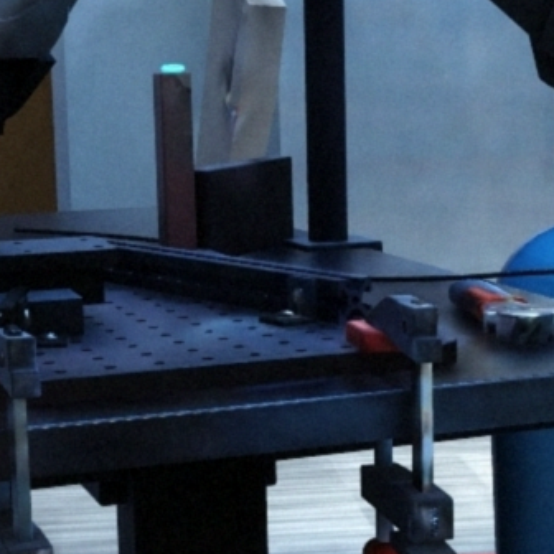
the spot at pixel x=539, y=427 z-depth	90.4 centimetres
depth reading for the spot at pixel x=78, y=450	71.6 centimetres
farther from viewpoint the spot at pixel x=234, y=144 vs the spot at pixel x=241, y=424	the spot at pixel x=234, y=144
depth reading for the spot at pixel x=546, y=457	118.8 centimetres
line length the spot at pixel x=304, y=323 to the spot at pixel x=234, y=144	49.8 centimetres
the spot at pixel x=112, y=401 distance from lens	75.4 centimetres
